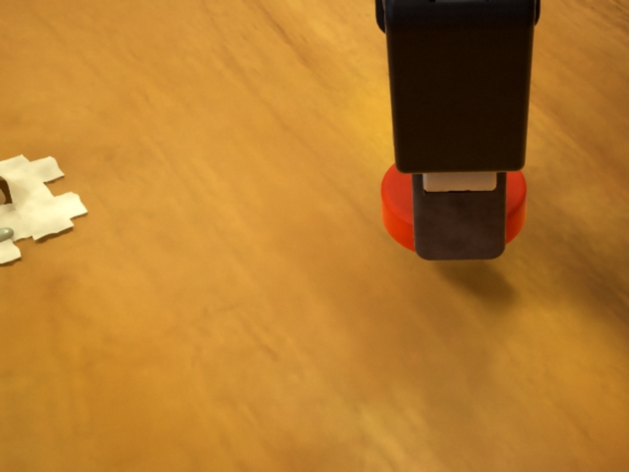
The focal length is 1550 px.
The distance of the surface at [384, 254] from the surface at [0, 273] is about 103 mm.
The depth of the surface at [0, 273] is 418 mm.
Looking at the surface at [510, 39] and the surface at [264, 395], what sits nearer the lens is the surface at [510, 39].
The distance from the camera to the surface at [0, 77] is 496 mm.
